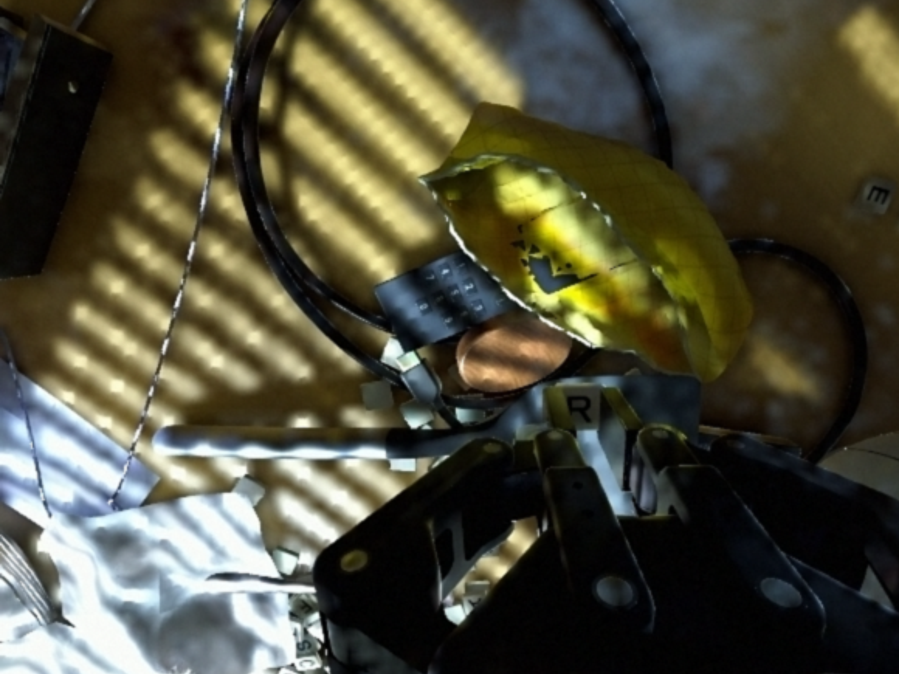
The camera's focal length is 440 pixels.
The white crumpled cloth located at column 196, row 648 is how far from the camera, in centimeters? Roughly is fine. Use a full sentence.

The distance between the lens and the white crumpled cloth located at column 196, row 648 is 33 centimeters.

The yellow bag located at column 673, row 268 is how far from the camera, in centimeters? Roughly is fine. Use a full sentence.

The distance between the lens and the yellow bag located at column 673, row 268 is 24 centimeters.

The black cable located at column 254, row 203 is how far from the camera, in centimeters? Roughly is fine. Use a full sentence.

The distance between the lens and the black cable located at column 254, row 203 is 26 centimeters.

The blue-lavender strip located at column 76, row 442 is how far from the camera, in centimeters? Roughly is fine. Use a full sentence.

The distance between the lens and the blue-lavender strip located at column 76, row 442 is 30 centimeters.

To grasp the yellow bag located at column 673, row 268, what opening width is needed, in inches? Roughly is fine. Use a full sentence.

Side to side, the width of the yellow bag located at column 673, row 268 is about 4 inches.

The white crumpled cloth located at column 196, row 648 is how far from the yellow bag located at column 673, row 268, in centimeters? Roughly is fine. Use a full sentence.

Taking depth into account, the yellow bag located at column 673, row 268 and the white crumpled cloth located at column 196, row 648 are 43 centimeters apart.

